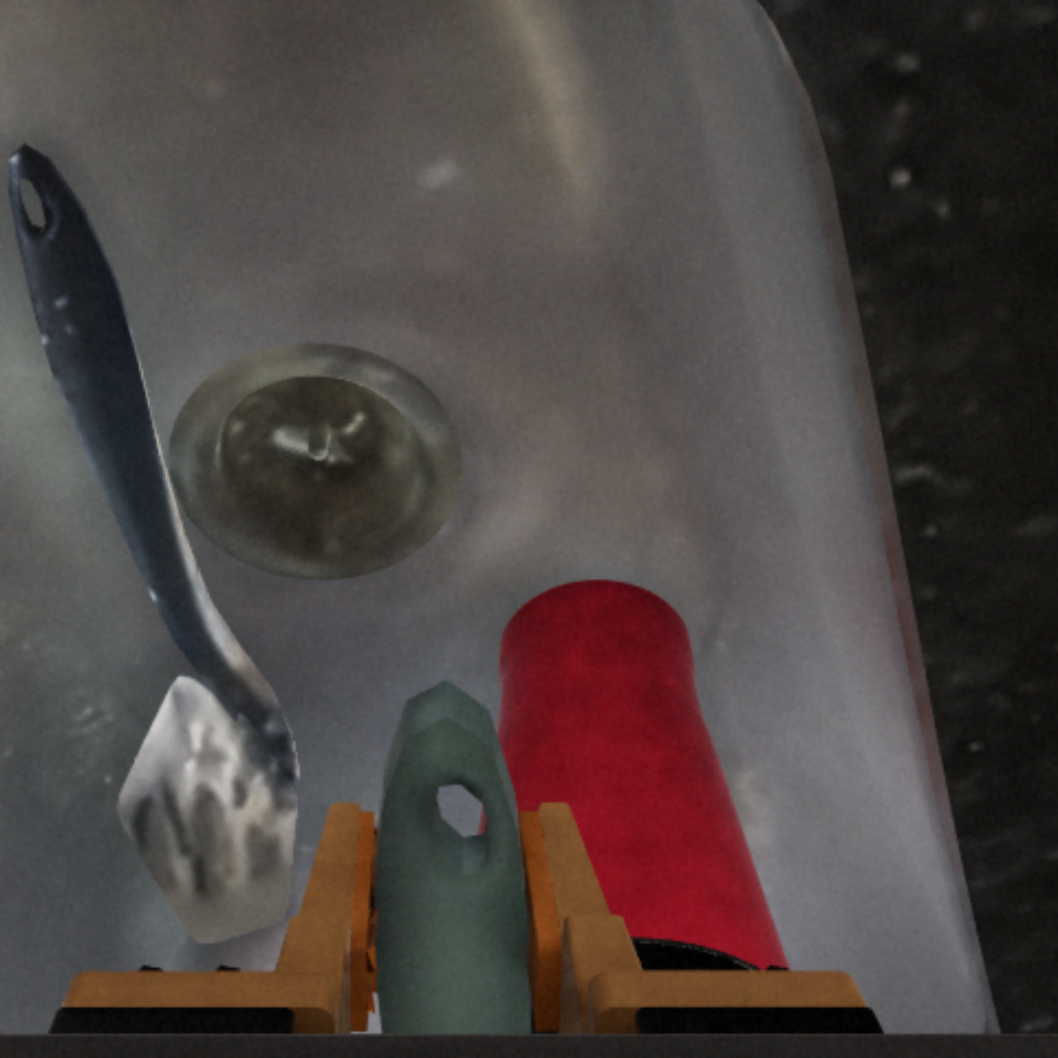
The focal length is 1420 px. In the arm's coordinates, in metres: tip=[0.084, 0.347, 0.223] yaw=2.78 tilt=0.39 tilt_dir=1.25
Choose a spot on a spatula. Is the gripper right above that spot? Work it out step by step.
Spatula: pixel (239, 849)
Going straight down, the gripper lands at: (422, 215)
Error right in the picture ≈ -0.060 m
Error up in the picture ≈ -0.206 m
Picture right, in the arm's axes = (cos(yaw), sin(yaw)) = (cos(2.78), sin(2.78)) = (-0.935, 0.354)
Picture up, in the arm's axes = (-sin(yaw), cos(yaw)) = (-0.354, -0.935)
Move = error right × picture right + error up × picture up = -0.060 × (-0.935, 0.354) + (-0.206) × (-0.354, -0.935) = (0.129, 0.171) m
Goal = tip + move = (0.084, 0.347) + (0.129, 0.171) = (0.213, 0.518) m
Distance to move = √(0.129² + 0.171²) = 0.214 m
Lined up (within 0.02 m)? 0.214 ≥ 0.02, so no
